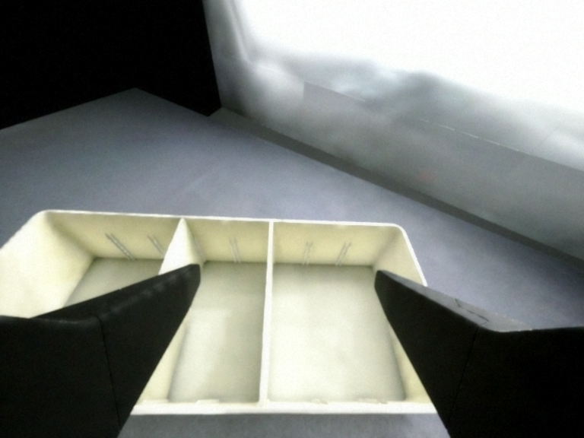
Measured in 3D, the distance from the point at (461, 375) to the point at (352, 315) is 142 mm.
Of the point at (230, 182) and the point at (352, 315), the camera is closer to the point at (352, 315).
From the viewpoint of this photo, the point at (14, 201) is 254 mm away.
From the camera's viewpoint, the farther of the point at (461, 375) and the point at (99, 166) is the point at (99, 166).
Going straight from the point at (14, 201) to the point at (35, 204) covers 26 mm.
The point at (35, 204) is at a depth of 254 mm.
